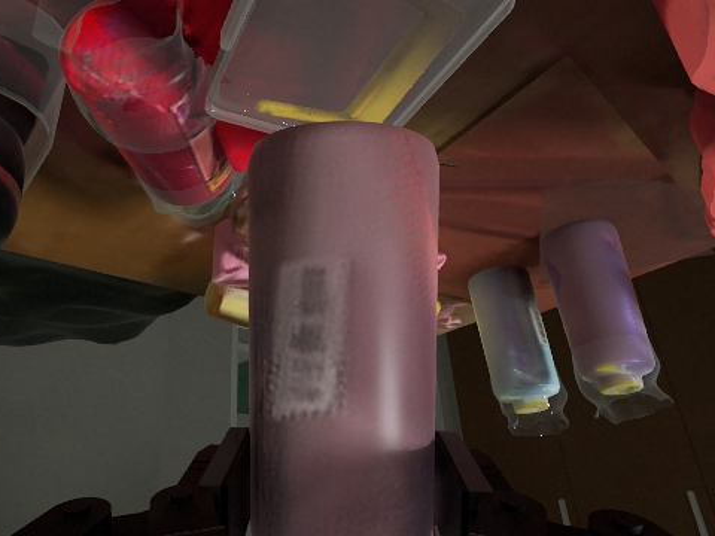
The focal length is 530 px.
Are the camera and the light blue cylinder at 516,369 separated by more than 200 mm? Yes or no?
Yes.

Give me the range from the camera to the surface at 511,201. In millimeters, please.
374

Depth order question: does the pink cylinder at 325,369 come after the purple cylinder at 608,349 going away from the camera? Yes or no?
No.

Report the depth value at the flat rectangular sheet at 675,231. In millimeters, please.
433

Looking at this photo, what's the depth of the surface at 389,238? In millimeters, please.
128

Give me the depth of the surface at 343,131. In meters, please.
0.128

